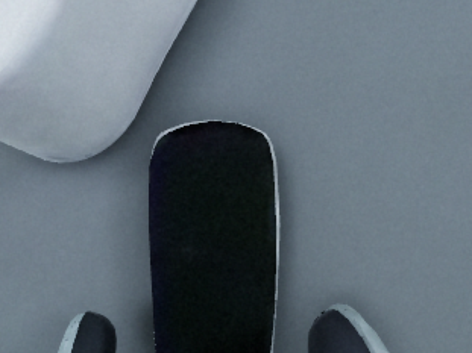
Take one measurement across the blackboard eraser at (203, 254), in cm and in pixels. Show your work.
Physical span ≈ 5.3 cm
Endpoints: (150, 254), (279, 254)
Span in the image = 279 − 150 = 129 px
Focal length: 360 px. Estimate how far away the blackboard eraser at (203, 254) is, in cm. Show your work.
Distance from the camera = focal length × physical span ÷ span in the image = 360 × 5.3 ÷ 129 = 14.8 cm
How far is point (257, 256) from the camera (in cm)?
14.6
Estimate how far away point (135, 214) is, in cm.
17.4
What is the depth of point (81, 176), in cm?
17.3
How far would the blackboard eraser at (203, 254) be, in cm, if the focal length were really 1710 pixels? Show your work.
Distance from the camera = focal length × physical span ÷ span in the image = 1710 × 5.3 ÷ 129 = 70.3 cm
